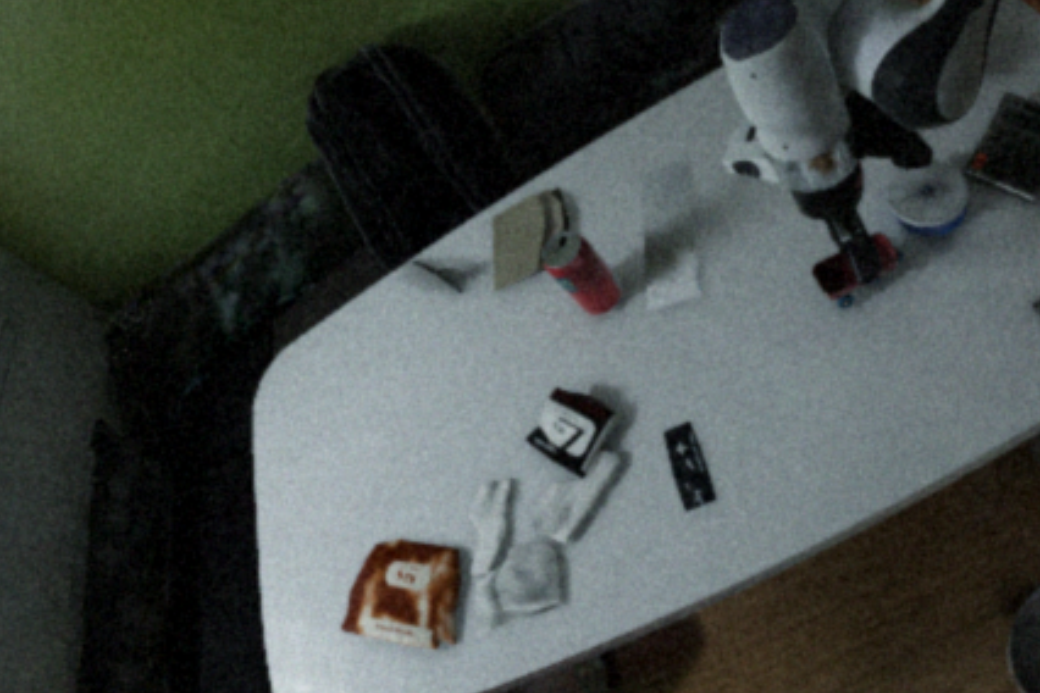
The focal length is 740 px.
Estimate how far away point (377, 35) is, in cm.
149.6
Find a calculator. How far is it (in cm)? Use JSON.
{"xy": [1011, 137], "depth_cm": 79.4}
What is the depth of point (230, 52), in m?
1.421
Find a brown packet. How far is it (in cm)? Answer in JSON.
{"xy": [399, 601], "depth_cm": 94.4}
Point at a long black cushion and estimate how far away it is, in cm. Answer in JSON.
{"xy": [675, 37], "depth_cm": 146.0}
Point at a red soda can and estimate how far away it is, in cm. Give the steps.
Position in the image: (587, 286)
Endpoints: (550, 236), (613, 307)
Size in pixels = √((613 − 550)² + (307 − 236)²) = 95 px
Real size ≈ 13.0 cm
Distance = focal length × real size / size in pixels = 740 × 13.0 / 95 = 101.3 cm
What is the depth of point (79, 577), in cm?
135.4
